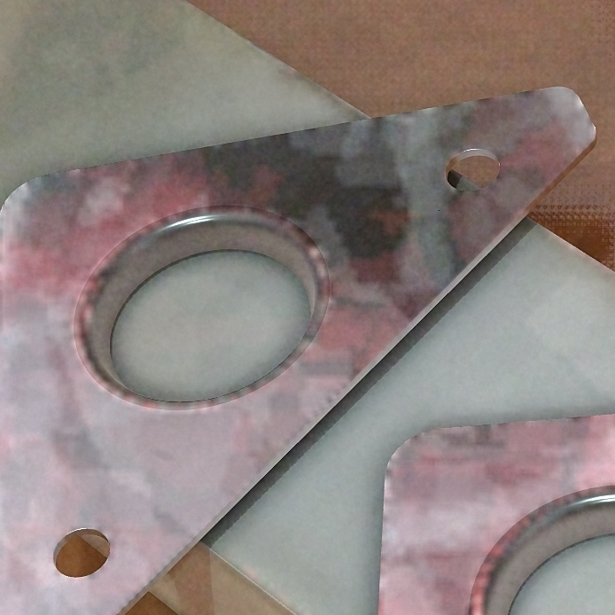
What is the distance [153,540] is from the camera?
51.9cm

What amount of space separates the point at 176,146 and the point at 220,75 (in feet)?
0.058

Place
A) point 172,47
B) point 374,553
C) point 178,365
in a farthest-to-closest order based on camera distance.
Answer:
point 172,47, point 178,365, point 374,553

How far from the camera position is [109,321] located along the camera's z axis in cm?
55.7

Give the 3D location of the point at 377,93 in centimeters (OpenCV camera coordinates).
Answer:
(1.4, -4.2, 63.8)

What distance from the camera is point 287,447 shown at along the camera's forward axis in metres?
0.526

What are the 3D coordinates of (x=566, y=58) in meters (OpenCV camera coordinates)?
(0.050, -0.048, 0.633)

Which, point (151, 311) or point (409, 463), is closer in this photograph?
point (409, 463)

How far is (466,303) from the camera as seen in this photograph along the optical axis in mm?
546

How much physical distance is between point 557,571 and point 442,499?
0.070ft

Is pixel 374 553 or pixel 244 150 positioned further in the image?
pixel 244 150

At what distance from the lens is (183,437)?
0.531m

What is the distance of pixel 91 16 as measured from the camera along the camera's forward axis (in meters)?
0.610

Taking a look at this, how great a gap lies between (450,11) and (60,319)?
5.23 inches

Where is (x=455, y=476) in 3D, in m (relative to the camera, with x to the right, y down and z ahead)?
(0.023, 0.027, 0.514)

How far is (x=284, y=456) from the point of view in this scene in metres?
0.533

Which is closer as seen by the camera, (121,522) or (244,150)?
(121,522)

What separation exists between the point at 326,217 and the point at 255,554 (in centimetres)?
6.5

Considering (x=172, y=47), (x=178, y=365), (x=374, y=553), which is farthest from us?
(x=172, y=47)

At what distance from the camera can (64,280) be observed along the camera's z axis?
0.559 m

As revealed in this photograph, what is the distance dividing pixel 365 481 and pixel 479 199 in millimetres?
55

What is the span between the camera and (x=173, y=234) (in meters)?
0.562
